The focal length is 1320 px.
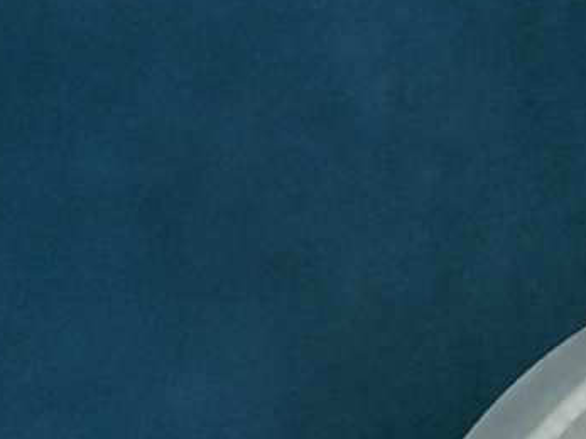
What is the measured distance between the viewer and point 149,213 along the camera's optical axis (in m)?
0.202

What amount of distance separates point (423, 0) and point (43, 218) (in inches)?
2.63

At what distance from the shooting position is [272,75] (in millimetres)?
203

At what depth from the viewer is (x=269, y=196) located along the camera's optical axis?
0.204m

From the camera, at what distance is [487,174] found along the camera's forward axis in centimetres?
21.0

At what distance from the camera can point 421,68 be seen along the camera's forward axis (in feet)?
0.679

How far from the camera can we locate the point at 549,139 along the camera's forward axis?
8.31 inches

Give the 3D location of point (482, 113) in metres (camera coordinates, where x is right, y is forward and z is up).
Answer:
(0.030, 0.209, 0.017)

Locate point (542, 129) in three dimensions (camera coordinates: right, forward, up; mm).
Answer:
(40, 211, 14)

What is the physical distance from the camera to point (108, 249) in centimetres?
20.1

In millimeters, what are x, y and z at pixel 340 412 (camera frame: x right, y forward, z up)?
(7, 209, -31)

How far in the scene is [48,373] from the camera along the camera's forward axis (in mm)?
201

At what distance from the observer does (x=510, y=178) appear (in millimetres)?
211

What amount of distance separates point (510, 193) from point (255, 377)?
0.050 metres
